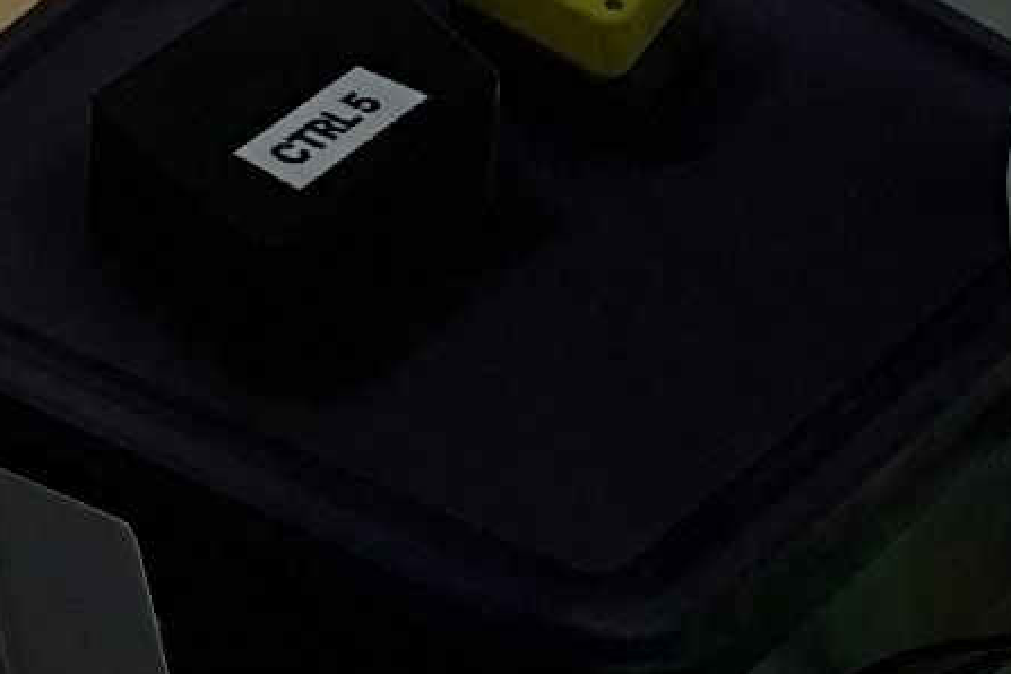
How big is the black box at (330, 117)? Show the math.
Real size ≈ 13.3 cm
Edge pixels: (133, 273), (447, 26)
Apparent size = √((447 − 133)² + (273 − 26)²) = 400 px
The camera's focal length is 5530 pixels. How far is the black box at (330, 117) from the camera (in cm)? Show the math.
Depth = focal length × real size ÷ apparent size = 5530 × 13.3 ÷ 400 = 183.9 cm
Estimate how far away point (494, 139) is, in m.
1.78
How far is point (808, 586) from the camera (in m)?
1.68
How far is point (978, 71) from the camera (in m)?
1.89
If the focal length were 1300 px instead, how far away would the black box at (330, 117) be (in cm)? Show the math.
Depth = focal length × real size ÷ apparent size = 1300 × 13.3 ÷ 400 = 43.2 cm
